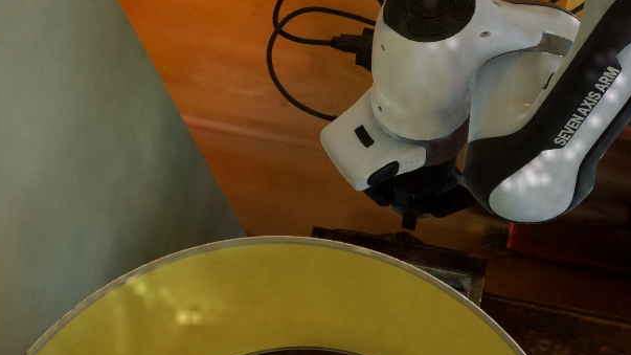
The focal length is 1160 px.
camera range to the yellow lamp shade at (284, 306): 668 mm
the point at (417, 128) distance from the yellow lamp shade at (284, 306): 332 mm
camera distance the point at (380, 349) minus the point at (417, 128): -222 mm
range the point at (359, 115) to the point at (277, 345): 288 mm
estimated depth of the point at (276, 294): 640 mm
